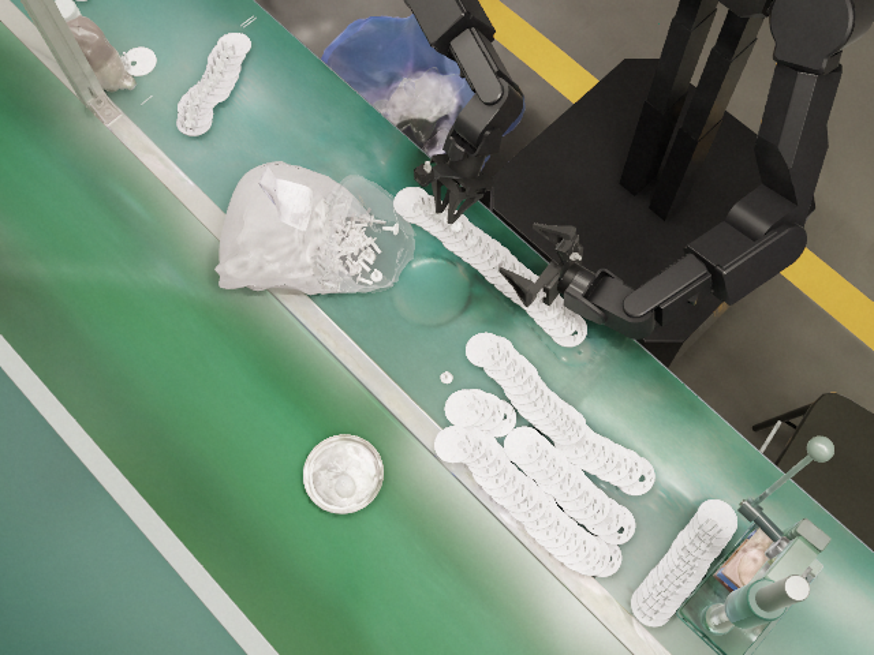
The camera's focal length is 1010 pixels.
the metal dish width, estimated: 0.13m.
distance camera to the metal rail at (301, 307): 1.78m.
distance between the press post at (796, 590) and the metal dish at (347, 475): 0.75m.
